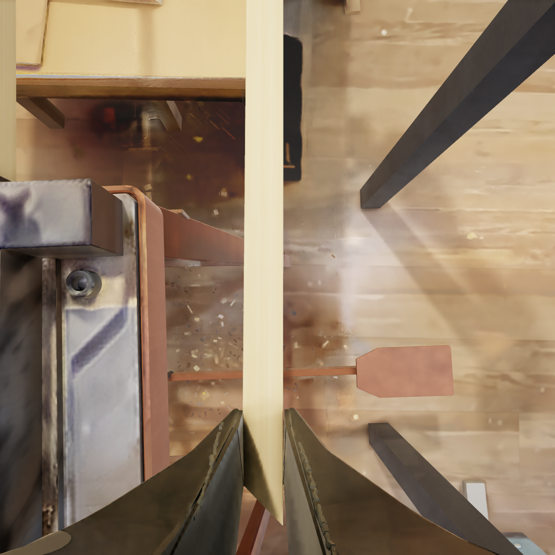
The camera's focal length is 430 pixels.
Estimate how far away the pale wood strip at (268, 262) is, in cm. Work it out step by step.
True size ≈ 1.0 cm
Endpoints: (244, 262), (283, 262)
Size in pixels = 283 - 244 = 39 px
Distance from the camera = focal length * true size / size in pixels = 430 * 1.0 / 39 = 11.0 cm
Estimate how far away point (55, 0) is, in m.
0.354
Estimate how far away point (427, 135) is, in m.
0.666
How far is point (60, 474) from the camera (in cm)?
19.0
